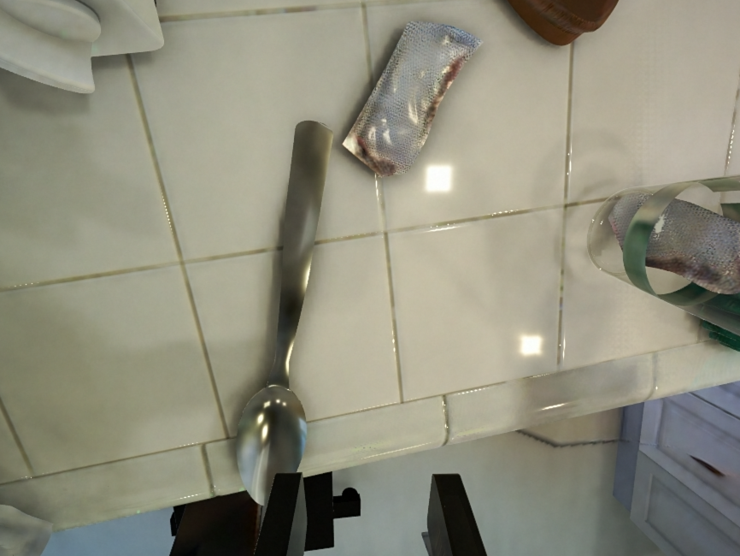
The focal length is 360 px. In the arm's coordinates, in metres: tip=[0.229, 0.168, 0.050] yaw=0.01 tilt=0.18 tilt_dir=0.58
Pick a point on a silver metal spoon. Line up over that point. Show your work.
Silver metal spoon: at (280, 434)
Going straight down, the gripper lands at: (328, 332)
Gap right in the picture ~ -0.031 m
Gap up in the picture ~ -0.063 m
Picture right, in the arm's axes = (cos(yaw), sin(yaw)) = (cos(0.01), sin(0.01)) = (1.000, 0.010)
Picture up, in the arm's axes = (-sin(yaw), cos(yaw)) = (-0.010, 1.000)
Move = gap right * picture right + gap up * picture up = -0.031 * (1.000, 0.010) + (-0.063) * (-0.010, 1.000) = (-0.030, -0.063) m
Goal = tip + move = (0.229, 0.168) + (-0.030, -0.063) = (0.199, 0.105) m
Length of the move = sqrt((-0.030)**2 + (-0.063)**2) = 0.070 m
Lined up before the move (within 0.02 m)? 0.070 >= 0.02, so no
